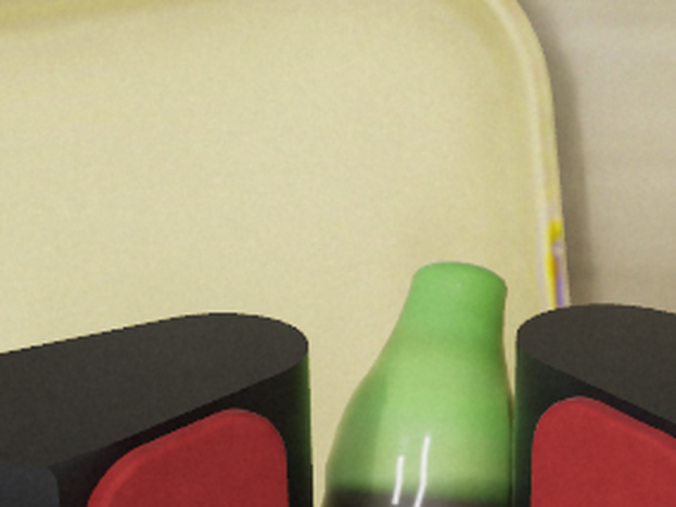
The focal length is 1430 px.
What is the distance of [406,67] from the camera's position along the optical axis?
1.092 ft

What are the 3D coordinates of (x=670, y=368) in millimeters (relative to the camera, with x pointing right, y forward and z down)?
(40, 172, 14)

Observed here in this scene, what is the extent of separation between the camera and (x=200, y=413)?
16.5 centimetres

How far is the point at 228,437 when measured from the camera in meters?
0.165

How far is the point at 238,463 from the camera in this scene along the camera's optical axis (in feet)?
0.549

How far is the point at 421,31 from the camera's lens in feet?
1.091

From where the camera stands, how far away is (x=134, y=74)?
352mm

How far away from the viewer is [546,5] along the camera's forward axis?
32.9 cm

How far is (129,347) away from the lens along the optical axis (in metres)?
0.182

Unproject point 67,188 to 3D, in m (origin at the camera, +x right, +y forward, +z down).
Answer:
(-0.066, 0.354, -0.016)

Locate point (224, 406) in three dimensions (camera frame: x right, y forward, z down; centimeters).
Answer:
(-1.3, 16.7, 1.8)

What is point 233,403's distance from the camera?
168 mm
